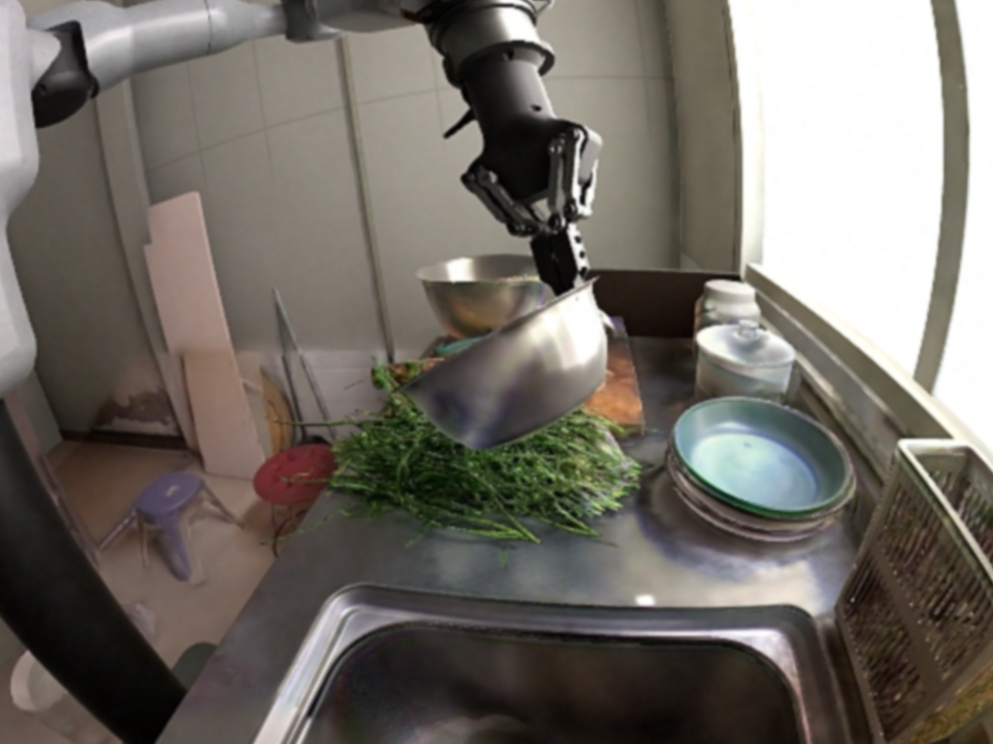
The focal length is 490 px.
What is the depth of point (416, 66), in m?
1.17
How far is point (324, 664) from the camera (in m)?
0.35
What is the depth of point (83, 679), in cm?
37.8
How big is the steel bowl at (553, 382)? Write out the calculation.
Real size ≈ 12.9 cm
Edge pixels: (435, 427), (605, 332)
Apparent size = √((605 − 435)² + (427 − 332)²) = 195 px
